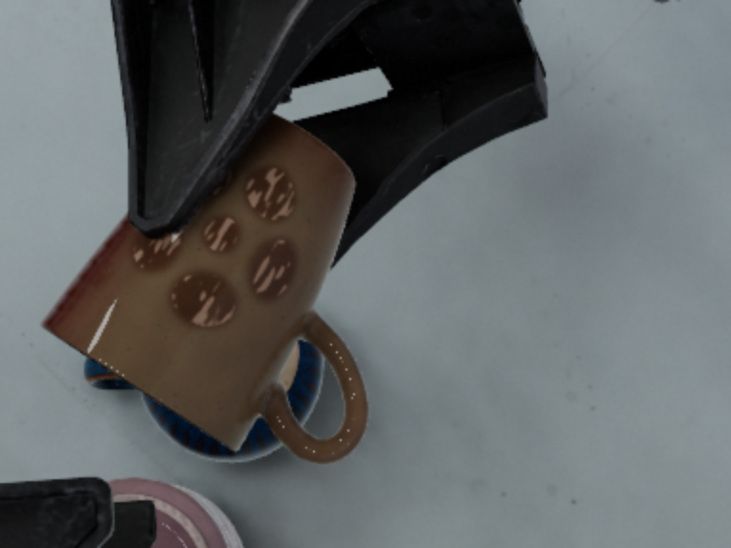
Q: Which one is more in the foreground, the spot at 94,369 or the brown mug at 172,308? Reply in plain English.
A: Between the spot at 94,369 and the brown mug at 172,308, the one that comes first in depth is the brown mug at 172,308.
Q: Which one is more in the foreground, the spot at 413,121 or the spot at 207,537? Reply in plain English.
A: Between the spot at 413,121 and the spot at 207,537, the one that comes first in depth is the spot at 413,121.
Q: Which one is more in the foreground, the spot at 79,321 or the spot at 439,50? Reply in plain English.
A: Between the spot at 79,321 and the spot at 439,50, the one that comes first in depth is the spot at 79,321.
Q: I'd like the distance from the camera to the spot at 271,371. Reply in plain English.
A: The depth of the spot at 271,371 is 32.3 centimetres.
Q: Camera-to-spot at 167,94 range? Reply in plain English.
A: In camera coordinates, the spot at 167,94 has a depth of 32.4 centimetres.
Q: Now find how far the brown mug at 172,308 is from the spot at 271,371. Reply in plain English.
A: The real-world distance between the spot at 271,371 and the brown mug at 172,308 is approximately 3.7 centimetres.
